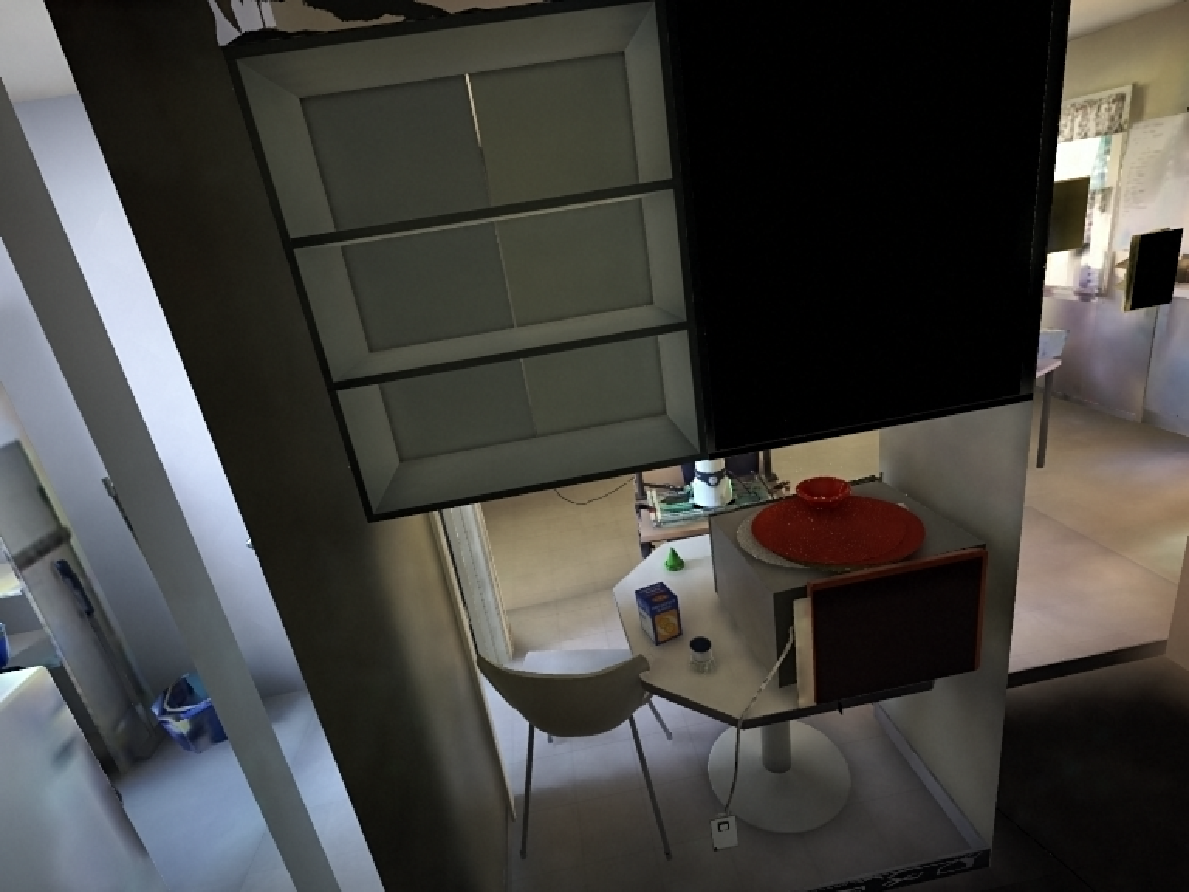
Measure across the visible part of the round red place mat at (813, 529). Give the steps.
Real size ≈ 37.9 cm
Endpoints: (752, 532), (904, 527)
Size in the image = √((904 - 752)² + (532 - 527)²) = 152 px
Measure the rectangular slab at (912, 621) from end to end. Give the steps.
Real size ≈ 46.4 cm
Endpoints: (795, 646), (984, 606)
Size in the image = √((984 - 795)² + (646 - 606)²) = 193 px
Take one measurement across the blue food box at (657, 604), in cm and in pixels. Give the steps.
Real size ≈ 16.9 cm
Endpoints: (653, 584), (665, 642)
Size in the image = √((665 - 653)² + (642 - 584)²) = 59 px
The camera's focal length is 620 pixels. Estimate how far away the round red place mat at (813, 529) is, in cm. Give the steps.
Depth = focal length · real size / size in the image = 620 · 37.9 / 152 = 154.6 cm
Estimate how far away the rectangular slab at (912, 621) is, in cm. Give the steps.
Depth = focal length · real size / size in the image = 620 · 46.4 / 193 = 149.1 cm
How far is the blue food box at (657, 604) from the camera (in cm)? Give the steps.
Depth = focal length · real size / size in the image = 620 · 16.9 / 59 = 177.6 cm
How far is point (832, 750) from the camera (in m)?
2.209
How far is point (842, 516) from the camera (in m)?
1.693
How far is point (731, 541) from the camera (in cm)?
169.3
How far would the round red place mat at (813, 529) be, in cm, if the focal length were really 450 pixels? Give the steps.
Depth = focal length · real size / size in the image = 450 · 37.9 / 152 = 112.2 cm
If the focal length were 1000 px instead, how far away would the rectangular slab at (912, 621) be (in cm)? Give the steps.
Depth = focal length · real size / size in the image = 1000 · 46.4 / 193 = 240.4 cm
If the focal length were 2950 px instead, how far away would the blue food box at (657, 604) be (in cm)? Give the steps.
Depth = focal length · real size / size in the image = 2950 · 16.9 / 59 = 845.0 cm
